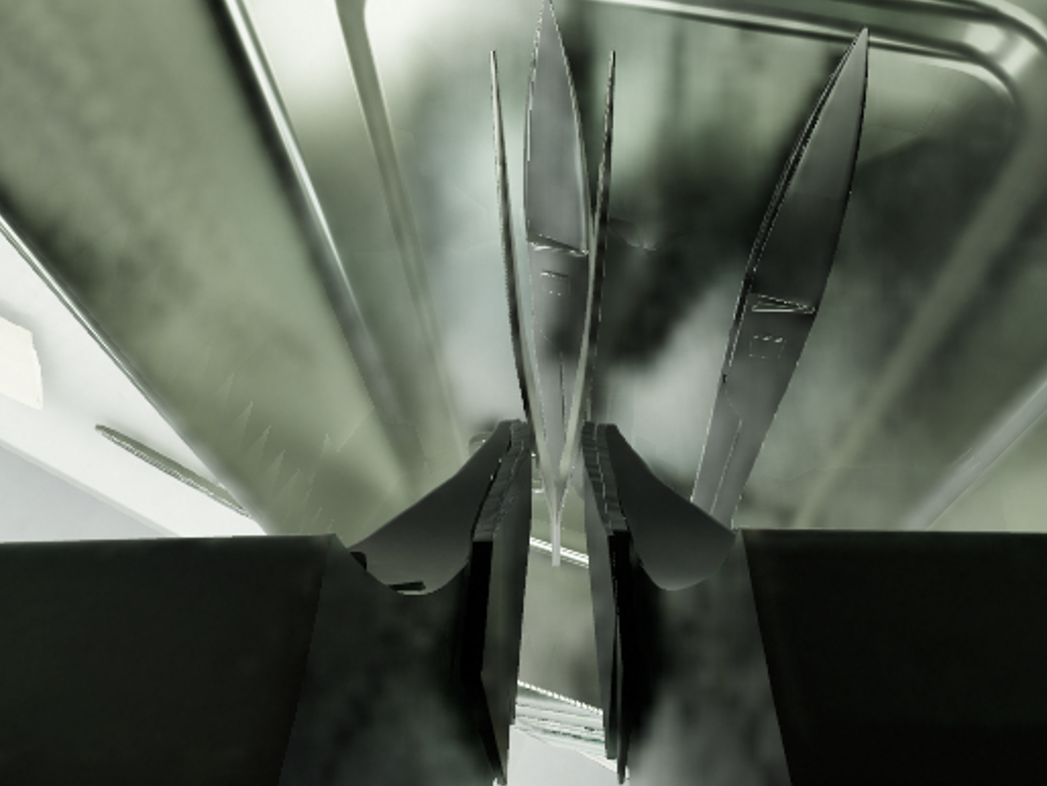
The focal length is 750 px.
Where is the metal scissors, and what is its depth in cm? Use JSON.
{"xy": [801, 220], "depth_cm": 9.9}
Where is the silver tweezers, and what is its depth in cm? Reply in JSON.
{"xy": [536, 436], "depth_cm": 13.3}
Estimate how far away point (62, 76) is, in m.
0.095
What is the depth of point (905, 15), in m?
0.080
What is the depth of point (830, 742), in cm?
3.0
